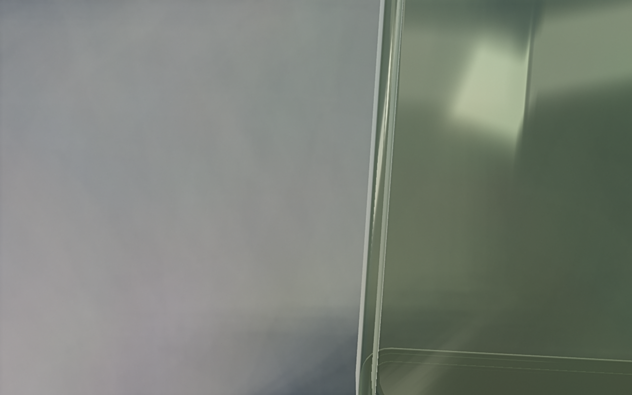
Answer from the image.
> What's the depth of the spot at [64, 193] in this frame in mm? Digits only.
92
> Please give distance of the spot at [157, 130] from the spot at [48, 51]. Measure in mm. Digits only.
15
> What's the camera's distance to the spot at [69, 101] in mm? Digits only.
88
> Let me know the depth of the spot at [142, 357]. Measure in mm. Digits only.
99
